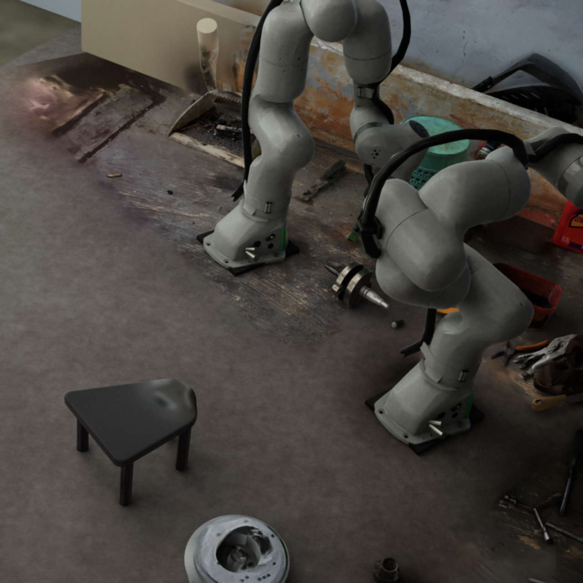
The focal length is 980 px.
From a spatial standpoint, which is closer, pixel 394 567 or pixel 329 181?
pixel 394 567

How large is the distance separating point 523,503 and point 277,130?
97.3cm

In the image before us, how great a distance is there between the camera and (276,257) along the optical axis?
246.7cm

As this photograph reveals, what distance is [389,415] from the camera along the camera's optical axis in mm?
2100

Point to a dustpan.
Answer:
[199,130]

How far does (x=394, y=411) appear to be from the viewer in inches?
81.99

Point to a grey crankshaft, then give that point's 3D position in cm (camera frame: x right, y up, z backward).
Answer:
[347,284], at (13.3, 1.7, -234.1)

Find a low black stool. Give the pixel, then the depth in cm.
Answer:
[159,416], 182.9 cm

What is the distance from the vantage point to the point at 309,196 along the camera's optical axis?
270.8cm

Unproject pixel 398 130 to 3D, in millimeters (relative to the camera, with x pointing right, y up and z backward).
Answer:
(257, 387, -2349)

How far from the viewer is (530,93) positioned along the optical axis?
104.89 inches

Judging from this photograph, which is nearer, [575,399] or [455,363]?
[455,363]

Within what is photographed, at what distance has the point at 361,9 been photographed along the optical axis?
2.109 metres

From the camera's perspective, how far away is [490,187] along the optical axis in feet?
5.352

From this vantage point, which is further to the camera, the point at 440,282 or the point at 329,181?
the point at 329,181

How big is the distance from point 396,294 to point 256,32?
2.593 feet

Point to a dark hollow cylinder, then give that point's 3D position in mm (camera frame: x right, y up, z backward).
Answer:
(390, 570), at (182, -515, -1811)

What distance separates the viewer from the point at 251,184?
7.815 ft

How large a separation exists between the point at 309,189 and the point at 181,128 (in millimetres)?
445

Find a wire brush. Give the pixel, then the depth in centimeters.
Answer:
(340, 168), 281.7 centimeters

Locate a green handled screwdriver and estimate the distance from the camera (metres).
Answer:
(578, 438), 2.128 metres

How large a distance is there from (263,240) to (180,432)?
73.9 cm

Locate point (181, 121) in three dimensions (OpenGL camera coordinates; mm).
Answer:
(-323, 498, -2878)
